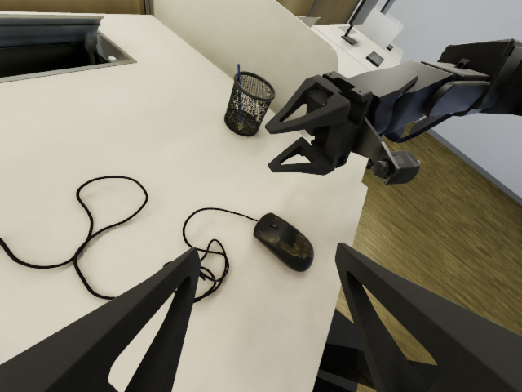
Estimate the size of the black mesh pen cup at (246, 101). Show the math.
Real span ≈ 12.7 cm
Endpoints: (232, 131), (259, 76)
Apparent span = √((259 - 232)² + (131 - 76)²) = 61 px
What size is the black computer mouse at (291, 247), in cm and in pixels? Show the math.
Real span ≈ 10.9 cm
Endpoints: (260, 218), (310, 265)
Apparent span = √((310 - 260)² + (265 - 218)²) = 69 px
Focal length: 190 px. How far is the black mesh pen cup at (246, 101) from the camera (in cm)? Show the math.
Distance from the camera = focal length × real span / apparent span = 190 × 12.7 / 61 = 39.6 cm
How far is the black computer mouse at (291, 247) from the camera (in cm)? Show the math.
Distance from the camera = focal length × real span / apparent span = 190 × 10.9 / 69 = 30.0 cm
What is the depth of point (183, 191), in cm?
30.1
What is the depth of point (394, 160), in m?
0.180
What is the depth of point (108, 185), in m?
0.262
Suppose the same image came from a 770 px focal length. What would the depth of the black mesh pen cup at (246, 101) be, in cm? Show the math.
Distance from the camera = focal length × real span / apparent span = 770 × 12.7 / 61 = 160.3 cm
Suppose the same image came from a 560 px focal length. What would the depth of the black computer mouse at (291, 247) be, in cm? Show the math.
Distance from the camera = focal length × real span / apparent span = 560 × 10.9 / 69 = 88.5 cm
